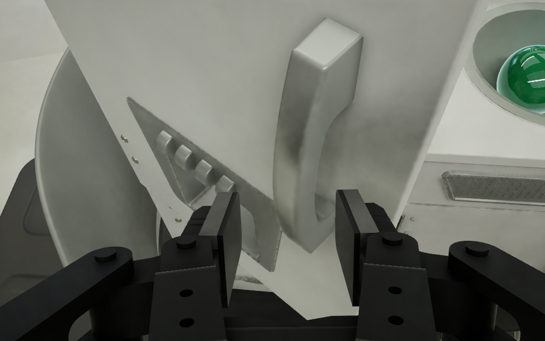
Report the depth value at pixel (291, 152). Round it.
15 centimeters
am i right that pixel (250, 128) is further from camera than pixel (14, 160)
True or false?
false
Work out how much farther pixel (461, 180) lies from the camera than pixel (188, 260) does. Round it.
29 centimeters
